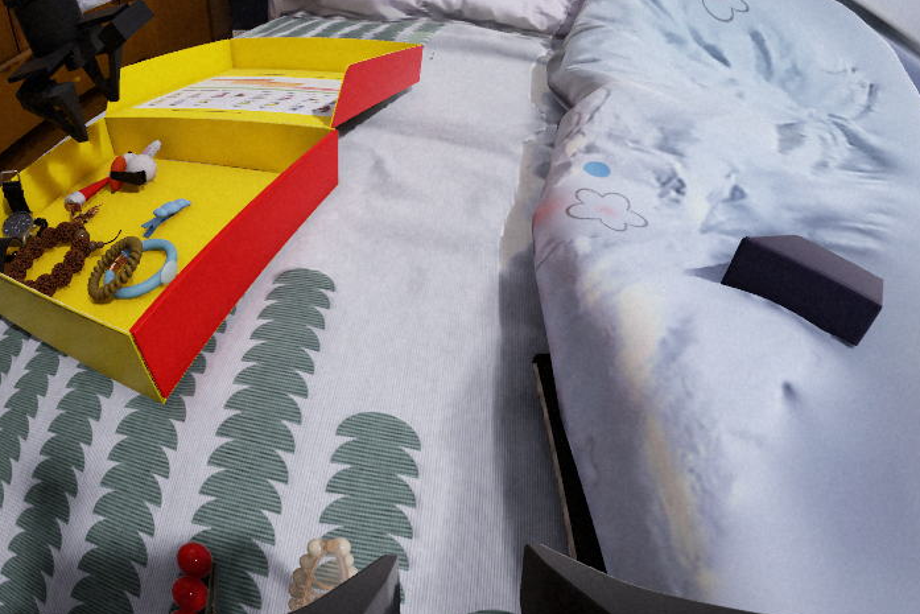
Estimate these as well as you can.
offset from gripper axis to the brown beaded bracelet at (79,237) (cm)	31.7 left; 10.2 up
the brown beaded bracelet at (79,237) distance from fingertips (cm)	40.4
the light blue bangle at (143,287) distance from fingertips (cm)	30.8
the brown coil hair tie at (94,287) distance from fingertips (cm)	33.7
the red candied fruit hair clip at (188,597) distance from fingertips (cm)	15.7
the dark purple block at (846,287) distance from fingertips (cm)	27.6
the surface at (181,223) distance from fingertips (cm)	38.2
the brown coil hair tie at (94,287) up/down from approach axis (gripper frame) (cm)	5.8 up
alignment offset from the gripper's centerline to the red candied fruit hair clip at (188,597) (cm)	11.7 left; 8.0 down
